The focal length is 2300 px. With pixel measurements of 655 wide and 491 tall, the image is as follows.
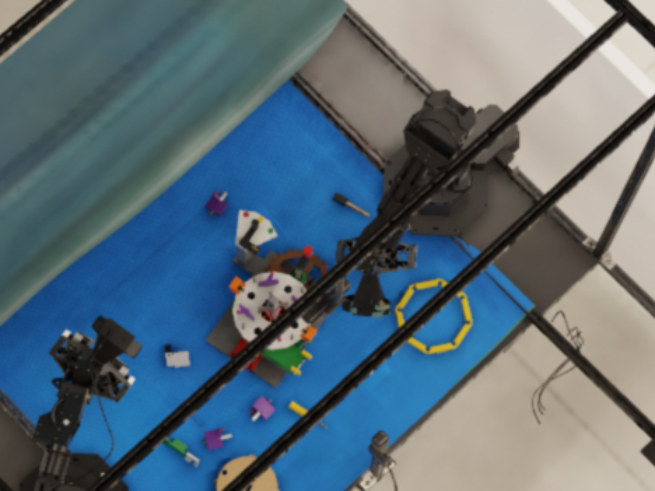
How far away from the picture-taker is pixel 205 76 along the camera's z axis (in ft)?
14.138

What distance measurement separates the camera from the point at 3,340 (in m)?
4.396

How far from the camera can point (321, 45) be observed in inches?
180.62

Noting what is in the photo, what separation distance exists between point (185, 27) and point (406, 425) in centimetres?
90.1

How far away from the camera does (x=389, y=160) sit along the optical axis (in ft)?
14.756

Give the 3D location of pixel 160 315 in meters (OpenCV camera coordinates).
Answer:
(-0.321, 0.134, 4.419)

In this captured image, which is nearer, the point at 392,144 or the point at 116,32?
the point at 116,32

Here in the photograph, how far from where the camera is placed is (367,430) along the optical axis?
14.324ft

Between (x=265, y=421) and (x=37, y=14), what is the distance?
1154 millimetres

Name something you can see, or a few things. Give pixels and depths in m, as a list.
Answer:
- round whitish plate (270,287): 4.363 m

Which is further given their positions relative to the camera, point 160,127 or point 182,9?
point 160,127

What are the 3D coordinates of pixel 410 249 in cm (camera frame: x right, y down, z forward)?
(15.7, 0.8, 433.1)

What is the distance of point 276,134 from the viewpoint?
453.0 cm

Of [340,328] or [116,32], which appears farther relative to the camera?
[340,328]

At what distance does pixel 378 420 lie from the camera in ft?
14.344

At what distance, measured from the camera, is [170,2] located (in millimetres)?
3849

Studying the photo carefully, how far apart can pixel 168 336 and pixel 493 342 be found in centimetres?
62.3

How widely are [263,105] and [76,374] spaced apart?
843 mm
